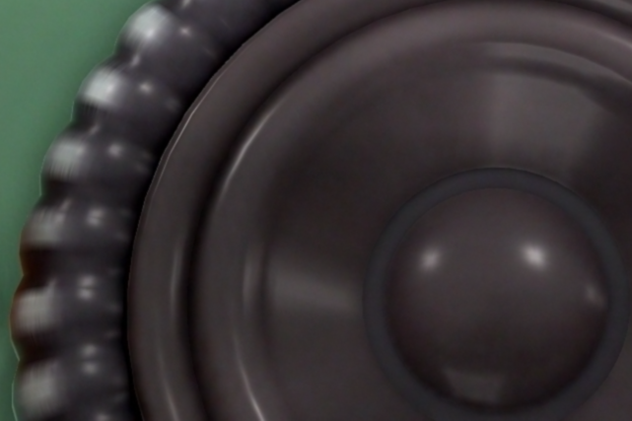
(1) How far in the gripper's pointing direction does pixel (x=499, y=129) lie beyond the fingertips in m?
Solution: 0.005 m from the fingertips.
